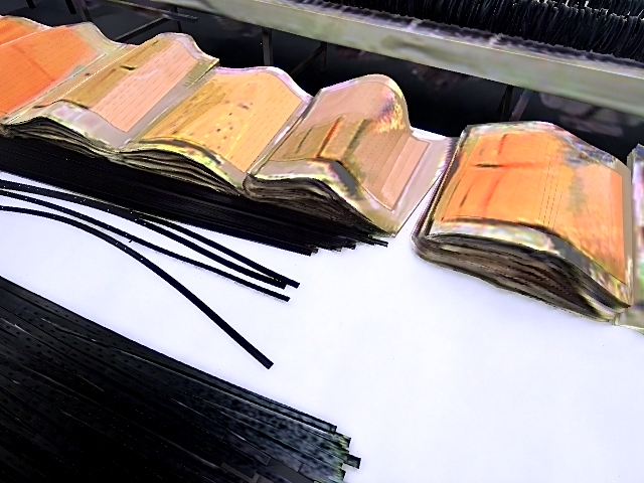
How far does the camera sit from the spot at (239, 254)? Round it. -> I'd say 76 centimeters.
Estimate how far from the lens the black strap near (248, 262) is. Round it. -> It's roughly 74 centimeters from the lens.
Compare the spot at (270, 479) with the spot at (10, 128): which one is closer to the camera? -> That would be the spot at (270, 479).
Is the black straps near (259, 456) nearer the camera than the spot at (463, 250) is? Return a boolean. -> True
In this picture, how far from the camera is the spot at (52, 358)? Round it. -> The depth is 59 centimeters.
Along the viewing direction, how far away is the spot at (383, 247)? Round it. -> The depth is 79 centimeters.
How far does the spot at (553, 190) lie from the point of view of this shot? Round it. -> The camera is 78 centimeters from the spot at (553, 190).
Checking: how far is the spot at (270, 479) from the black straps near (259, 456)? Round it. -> I'd say 3 centimeters.
